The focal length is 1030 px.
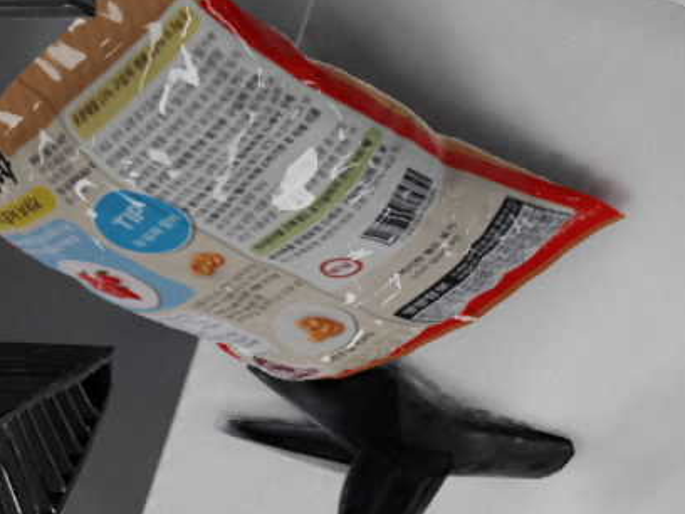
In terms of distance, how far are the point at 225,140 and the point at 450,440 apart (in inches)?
10.33

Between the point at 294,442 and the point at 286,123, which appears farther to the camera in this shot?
the point at 294,442

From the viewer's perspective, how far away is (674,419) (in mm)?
493

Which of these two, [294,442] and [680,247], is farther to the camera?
[294,442]

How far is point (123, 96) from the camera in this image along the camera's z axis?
28.7 centimetres

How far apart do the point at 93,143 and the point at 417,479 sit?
0.252 meters

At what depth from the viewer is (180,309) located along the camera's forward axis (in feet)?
1.189

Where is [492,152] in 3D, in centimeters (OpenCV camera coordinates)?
(5.3, -3.7, 36.0)

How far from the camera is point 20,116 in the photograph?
313 mm

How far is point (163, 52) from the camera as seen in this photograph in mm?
276

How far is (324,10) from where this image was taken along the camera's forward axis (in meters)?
0.320

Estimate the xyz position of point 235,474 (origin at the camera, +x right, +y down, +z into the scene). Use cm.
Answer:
(-6.1, 12.6, 59.9)

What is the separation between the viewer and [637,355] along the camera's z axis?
0.452m

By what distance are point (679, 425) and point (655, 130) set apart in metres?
0.210

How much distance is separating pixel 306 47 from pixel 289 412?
24.8 centimetres

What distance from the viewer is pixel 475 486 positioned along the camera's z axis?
577 millimetres
